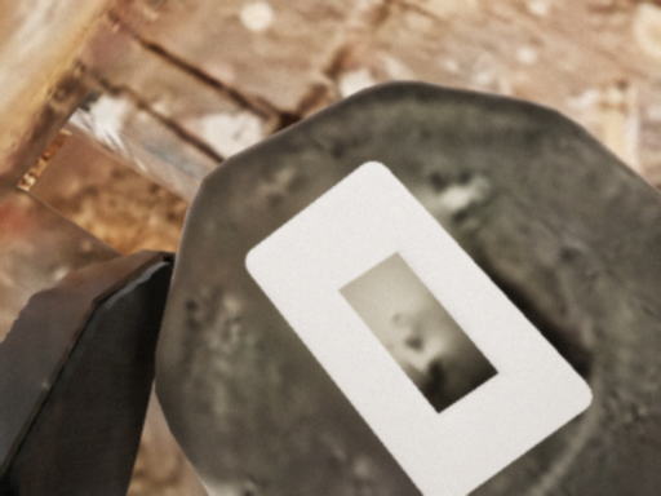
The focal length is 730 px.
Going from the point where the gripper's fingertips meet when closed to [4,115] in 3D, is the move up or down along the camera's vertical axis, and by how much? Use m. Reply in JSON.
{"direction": "up", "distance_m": 0.028}

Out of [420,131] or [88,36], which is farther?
[88,36]

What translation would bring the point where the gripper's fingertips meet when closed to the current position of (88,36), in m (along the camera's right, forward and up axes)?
(-0.058, 0.028, 0.044)

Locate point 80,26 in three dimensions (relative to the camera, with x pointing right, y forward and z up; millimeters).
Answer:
(-46, 136, 41)

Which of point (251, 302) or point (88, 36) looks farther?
point (88, 36)

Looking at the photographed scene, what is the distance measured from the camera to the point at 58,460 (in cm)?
6.8

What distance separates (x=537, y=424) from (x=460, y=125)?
37 millimetres

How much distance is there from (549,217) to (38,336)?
59mm

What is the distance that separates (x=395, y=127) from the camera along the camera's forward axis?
92mm

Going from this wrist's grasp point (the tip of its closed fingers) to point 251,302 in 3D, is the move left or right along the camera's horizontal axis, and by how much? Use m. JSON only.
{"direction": "left", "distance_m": 0.022}

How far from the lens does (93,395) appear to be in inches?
3.01

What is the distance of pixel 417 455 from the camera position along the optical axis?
0.08 m

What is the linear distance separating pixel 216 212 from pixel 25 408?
0.04 m

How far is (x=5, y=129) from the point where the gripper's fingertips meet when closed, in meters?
0.08

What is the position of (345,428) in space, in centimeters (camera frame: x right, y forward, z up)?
(0.2, 8.5, -2.1)

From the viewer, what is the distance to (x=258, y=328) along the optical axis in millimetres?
88

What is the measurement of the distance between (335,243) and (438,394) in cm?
2.1

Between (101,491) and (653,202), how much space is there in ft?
0.24

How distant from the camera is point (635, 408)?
0.08 m

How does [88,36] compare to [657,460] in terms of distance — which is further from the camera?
[88,36]

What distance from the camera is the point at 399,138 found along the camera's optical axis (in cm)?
9.2

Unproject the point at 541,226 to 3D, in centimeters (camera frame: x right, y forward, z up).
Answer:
(2.6, 8.9, 0.3)

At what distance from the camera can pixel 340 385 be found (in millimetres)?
83

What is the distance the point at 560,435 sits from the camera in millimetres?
84
